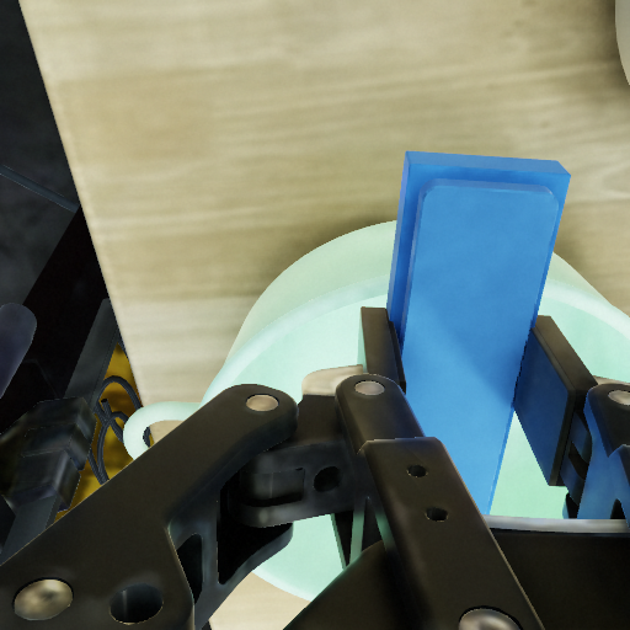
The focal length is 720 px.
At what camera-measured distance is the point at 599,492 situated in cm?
11.1

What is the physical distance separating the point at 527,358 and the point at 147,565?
10.2 centimetres

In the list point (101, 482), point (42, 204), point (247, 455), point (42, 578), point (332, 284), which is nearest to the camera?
point (42, 578)

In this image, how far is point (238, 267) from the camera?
0.247 meters

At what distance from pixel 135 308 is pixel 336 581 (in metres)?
0.184

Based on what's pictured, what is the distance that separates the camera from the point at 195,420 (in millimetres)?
113

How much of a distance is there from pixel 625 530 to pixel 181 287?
182 mm

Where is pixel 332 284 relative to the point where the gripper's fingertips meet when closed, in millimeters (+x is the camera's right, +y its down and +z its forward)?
(-27, -17, 26)

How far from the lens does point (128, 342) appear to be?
266 mm

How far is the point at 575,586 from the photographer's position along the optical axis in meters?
0.087

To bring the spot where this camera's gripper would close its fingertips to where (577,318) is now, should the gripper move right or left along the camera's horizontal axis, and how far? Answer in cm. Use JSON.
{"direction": "right", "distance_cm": 6.0}

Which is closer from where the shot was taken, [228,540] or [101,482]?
[228,540]

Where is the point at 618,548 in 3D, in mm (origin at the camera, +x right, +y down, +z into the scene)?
(39, 30, 94)

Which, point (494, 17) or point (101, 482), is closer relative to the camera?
point (494, 17)

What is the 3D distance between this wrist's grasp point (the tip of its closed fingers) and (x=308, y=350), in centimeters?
9.9

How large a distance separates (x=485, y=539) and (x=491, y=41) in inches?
6.31

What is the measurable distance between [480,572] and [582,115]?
0.571 feet

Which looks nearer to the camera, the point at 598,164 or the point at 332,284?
the point at 332,284

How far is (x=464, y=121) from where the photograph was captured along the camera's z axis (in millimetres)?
217

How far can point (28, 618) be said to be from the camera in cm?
7.7

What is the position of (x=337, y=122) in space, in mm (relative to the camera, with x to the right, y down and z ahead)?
(7, -58, 217)

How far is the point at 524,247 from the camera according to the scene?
0.144 metres

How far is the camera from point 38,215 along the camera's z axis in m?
1.088

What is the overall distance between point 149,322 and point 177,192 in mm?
54

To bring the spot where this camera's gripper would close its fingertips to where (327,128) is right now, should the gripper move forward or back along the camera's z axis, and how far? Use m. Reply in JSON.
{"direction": "forward", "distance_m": 0.047}

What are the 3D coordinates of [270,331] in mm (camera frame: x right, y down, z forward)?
(-12, 4, 194)

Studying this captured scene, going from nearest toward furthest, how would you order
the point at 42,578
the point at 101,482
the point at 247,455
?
1. the point at 42,578
2. the point at 247,455
3. the point at 101,482
